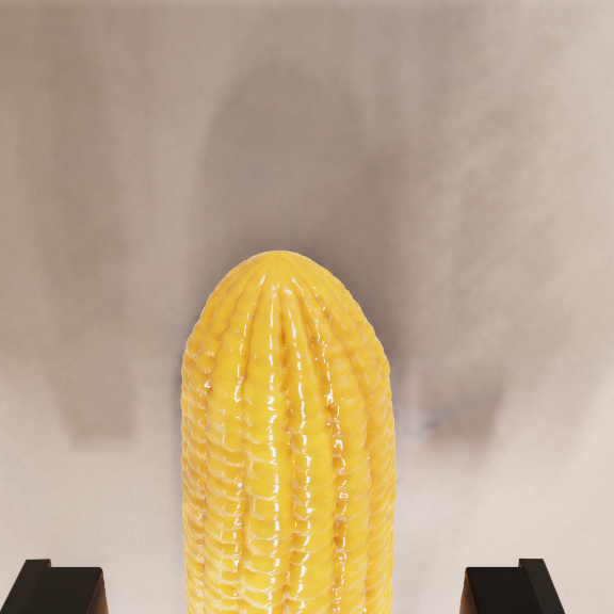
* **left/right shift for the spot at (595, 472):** right: 2.9 inches
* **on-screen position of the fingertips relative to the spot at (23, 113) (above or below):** below
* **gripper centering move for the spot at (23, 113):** left: 1.8 inches, up: 3.5 inches
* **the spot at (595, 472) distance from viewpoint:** 7.4 inches
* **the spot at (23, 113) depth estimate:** 5.6 inches
